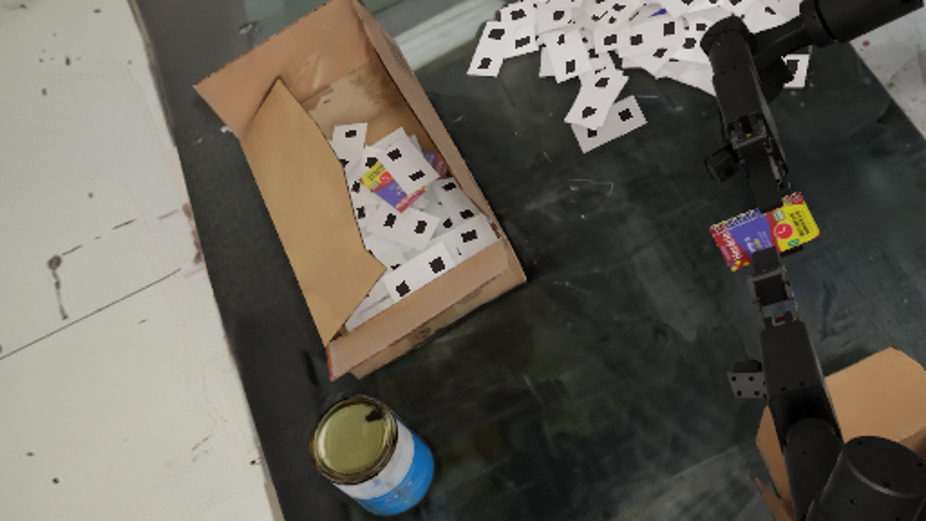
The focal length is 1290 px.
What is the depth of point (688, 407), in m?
1.478
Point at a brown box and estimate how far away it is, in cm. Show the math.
Location: (257, 104)
Edges: (267, 38), (434, 335)
Span in pixels = √((434 − 267)² + (335 − 38)²) = 341 px
Physical span ≈ 43.8 cm
Distance = focal length × physical span / span in pixels = 1290 × 43.8 / 341 = 165.7 cm
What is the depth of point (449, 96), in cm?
181.2
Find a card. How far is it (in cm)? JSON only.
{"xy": [351, 134], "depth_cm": 178.1}
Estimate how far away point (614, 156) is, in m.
1.672
